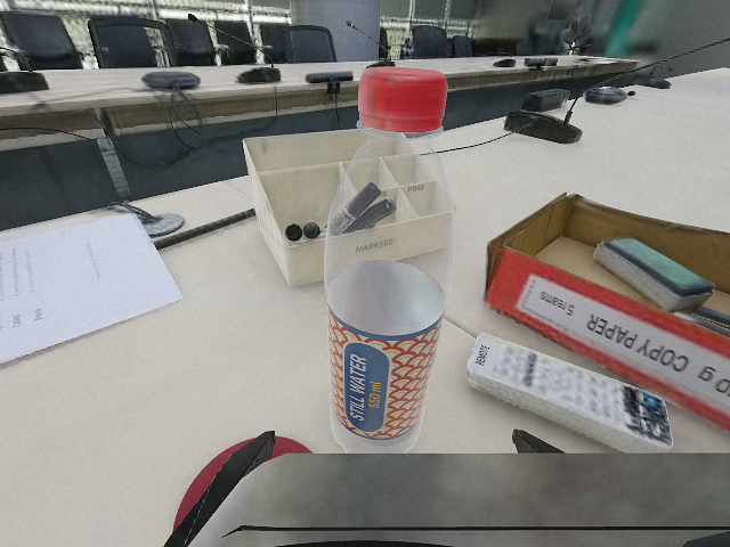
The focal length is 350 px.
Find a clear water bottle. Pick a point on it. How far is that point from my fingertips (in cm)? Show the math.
Where the fingertips would meet: at (398, 423), depth ≈ 12.2 cm
Clear water bottle: at (397, 251), depth ≈ 13.5 cm
Ahead = object depth - fingertip depth = 13.5 - 12.2 = 1.3 cm
Right of the fingertips ≈ 0.1 cm
Down from the fingertips ≈ -6.2 cm
Distance = sqrt(ahead^2 + right^2 + down^2) = sqrt(1.3^2 + 0.1^2 + (-6.2)^2) = 6.3 cm
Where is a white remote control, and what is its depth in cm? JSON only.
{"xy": [609, 401], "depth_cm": 25.0}
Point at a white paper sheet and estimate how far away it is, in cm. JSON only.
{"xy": [45, 301], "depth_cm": 33.2}
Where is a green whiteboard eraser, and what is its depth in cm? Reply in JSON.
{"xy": [632, 267], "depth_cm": 39.1}
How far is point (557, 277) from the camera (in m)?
0.304
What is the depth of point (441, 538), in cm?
1.4
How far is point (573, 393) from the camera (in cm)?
25.4
